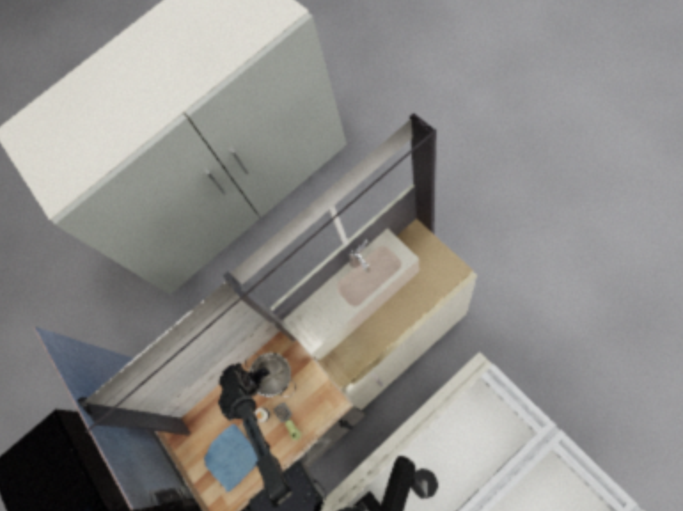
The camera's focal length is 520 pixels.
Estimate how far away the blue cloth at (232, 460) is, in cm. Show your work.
Actual size ≈ 10.7 cm
Endpoints: (214, 439), (246, 475)
Size in pixels = sqrt((246 - 214)^2 + (475 - 439)^2) = 48 px
Distance = focal length * actual size / size in pixels = 520 * 10.7 / 48 = 115.9 cm
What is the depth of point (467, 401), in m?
1.17
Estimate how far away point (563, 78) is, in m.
1.94
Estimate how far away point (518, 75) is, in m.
1.99
